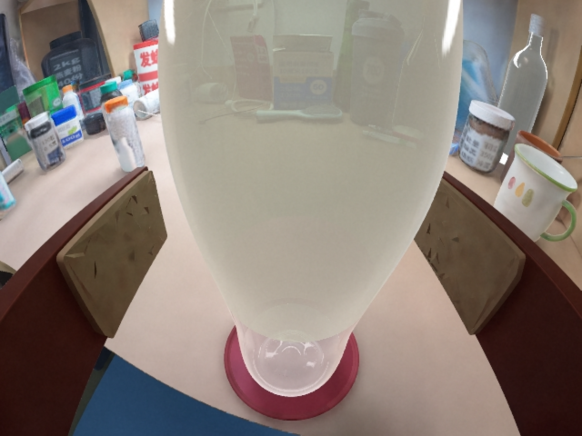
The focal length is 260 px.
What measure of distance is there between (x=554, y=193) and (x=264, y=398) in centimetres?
33.2

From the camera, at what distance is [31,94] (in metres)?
0.33

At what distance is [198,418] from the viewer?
641 millimetres

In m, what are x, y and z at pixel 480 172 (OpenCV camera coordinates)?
(0.312, -0.075, 0.350)

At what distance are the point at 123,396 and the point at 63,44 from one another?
1168 millimetres

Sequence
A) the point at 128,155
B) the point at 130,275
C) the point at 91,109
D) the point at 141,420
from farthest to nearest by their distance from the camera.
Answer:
the point at 141,420
the point at 91,109
the point at 128,155
the point at 130,275

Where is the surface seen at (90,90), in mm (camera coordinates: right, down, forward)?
(-500, -319, 467)

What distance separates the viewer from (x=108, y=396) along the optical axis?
635 millimetres

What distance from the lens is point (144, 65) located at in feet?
1.75

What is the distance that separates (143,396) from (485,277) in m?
1.03

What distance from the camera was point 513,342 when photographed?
33mm

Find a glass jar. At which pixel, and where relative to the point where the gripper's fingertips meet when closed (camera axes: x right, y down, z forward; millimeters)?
[485, 142], offset (298, -113, 245)

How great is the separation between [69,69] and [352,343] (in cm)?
90.9

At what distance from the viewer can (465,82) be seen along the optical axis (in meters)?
0.38

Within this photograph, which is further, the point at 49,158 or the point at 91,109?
the point at 91,109

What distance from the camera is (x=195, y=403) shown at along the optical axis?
0.68 meters

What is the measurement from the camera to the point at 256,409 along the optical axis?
0.13 m

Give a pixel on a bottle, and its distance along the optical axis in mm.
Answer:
(293,90), 25 mm

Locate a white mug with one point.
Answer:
(522, 198)

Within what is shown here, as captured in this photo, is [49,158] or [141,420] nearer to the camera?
[49,158]
